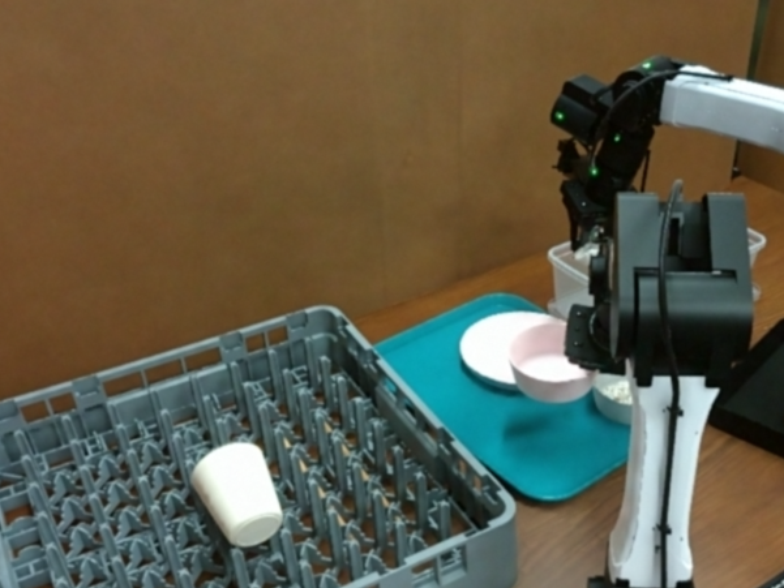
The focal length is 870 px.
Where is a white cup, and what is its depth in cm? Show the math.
Position in the image: (241, 516)
Edge pixels: (217, 449), (263, 540)
Size in the image = sqrt((263 - 217)^2 + (540 - 449)^2) = 102 px
True size: about 10.3 cm
Distance = focal length * true size / size in the image = 870 * 10.3 / 102 = 87.9 cm
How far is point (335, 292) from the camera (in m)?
1.341
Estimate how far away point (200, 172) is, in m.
1.125
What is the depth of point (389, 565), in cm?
97.3
